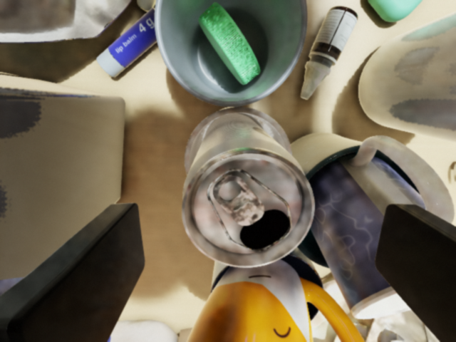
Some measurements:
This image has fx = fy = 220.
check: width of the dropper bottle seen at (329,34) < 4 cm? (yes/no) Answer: Yes.
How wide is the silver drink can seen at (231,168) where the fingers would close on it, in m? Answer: Around 0.059 m.
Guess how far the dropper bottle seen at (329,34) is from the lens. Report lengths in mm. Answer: Around 187 mm.
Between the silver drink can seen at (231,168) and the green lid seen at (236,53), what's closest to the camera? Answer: The silver drink can.
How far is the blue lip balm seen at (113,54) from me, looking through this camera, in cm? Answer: Around 19.4 cm.
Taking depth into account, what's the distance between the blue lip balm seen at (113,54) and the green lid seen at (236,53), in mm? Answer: Around 113 mm.
